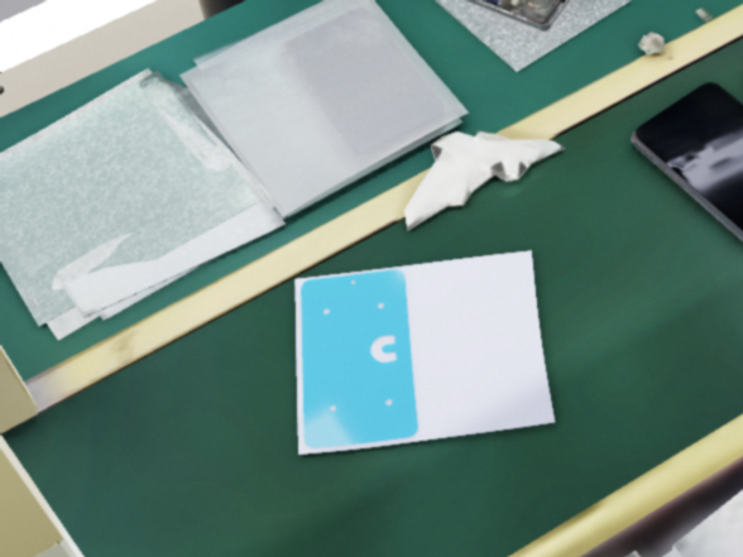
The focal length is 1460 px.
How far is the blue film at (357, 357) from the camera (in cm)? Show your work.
Physical span ≈ 11.0 cm
Opposite edges: (302, 363), (411, 353)
Span in pixels = sqrt((411 - 302)^2 + (363 - 353)^2) = 109 px
Distance from the camera = focal length * physical span / span in pixels = 1460 * 11.0 / 109 = 147.3 cm
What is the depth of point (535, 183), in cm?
157.5
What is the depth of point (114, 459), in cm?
141.4
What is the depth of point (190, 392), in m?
1.45
